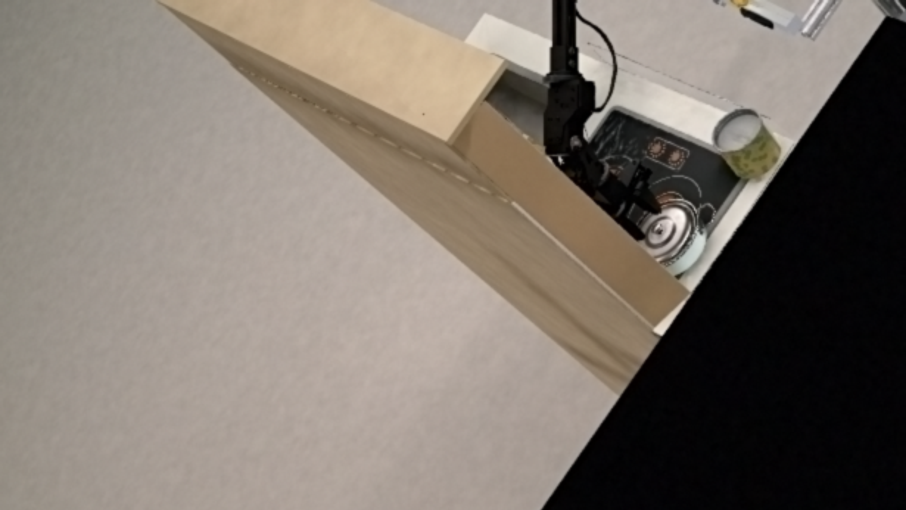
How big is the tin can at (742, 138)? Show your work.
Physical size ≈ 8.5 cm
Edges: (724, 115), (768, 170)
Size in pixels = √((768 − 724)² + (170 − 115)²) = 70 px
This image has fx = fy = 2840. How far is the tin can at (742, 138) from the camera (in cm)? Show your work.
Depth = focal length × physical size ÷ size in pixels = 2840 × 8.5 ÷ 70 = 344.9 cm
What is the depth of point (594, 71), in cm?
365.7
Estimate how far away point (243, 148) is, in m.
5.191
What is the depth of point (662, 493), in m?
2.938
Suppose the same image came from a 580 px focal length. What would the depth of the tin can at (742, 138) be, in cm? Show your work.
Depth = focal length × physical size ÷ size in pixels = 580 × 8.5 ÷ 70 = 70.4 cm
